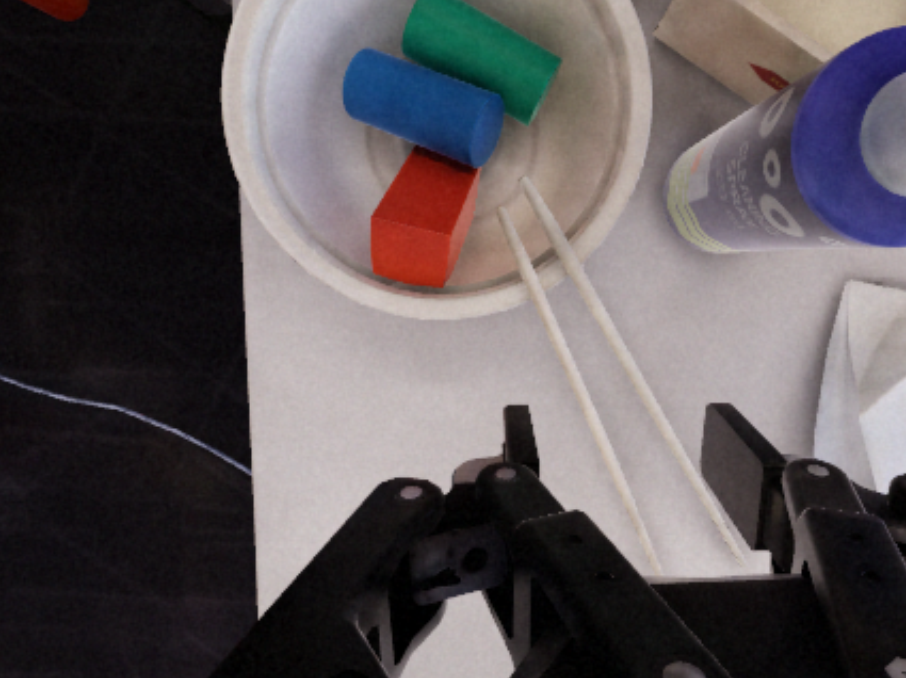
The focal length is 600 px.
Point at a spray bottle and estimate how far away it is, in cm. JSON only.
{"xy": [862, 101], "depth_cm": 13.3}
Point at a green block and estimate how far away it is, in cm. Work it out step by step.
Pixel: (531, 75)
Edges: (409, 14), (547, 93)
Apparent size = √((547 − 409)² + (93 − 14)²) = 159 px
Real size ≈ 6.1 cm
Depth = focal length × real size / apparent size = 600 × 6.1 / 159 = 23.0 cm
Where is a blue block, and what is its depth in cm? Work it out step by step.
Pixel: (397, 111)
Edges: (345, 74), (499, 136)
Apparent size = √((499 − 345)² + (136 − 74)²) = 166 px
Real size ≈ 6.5 cm
Depth = focal length × real size / apparent size = 600 × 6.5 / 166 = 23.5 cm
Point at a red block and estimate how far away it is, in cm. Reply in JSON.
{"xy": [401, 237], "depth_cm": 21.2}
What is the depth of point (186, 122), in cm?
100.5
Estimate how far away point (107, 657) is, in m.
1.14
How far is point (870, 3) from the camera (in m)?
0.26
